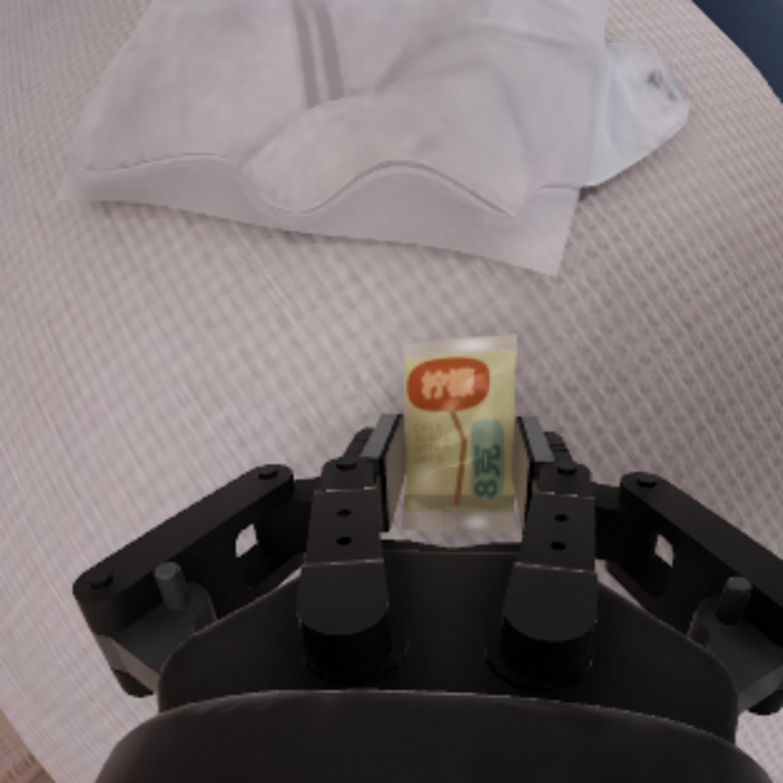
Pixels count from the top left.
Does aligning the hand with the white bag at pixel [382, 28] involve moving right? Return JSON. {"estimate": false}
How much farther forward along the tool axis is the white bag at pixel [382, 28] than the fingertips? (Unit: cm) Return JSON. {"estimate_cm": 8.0}
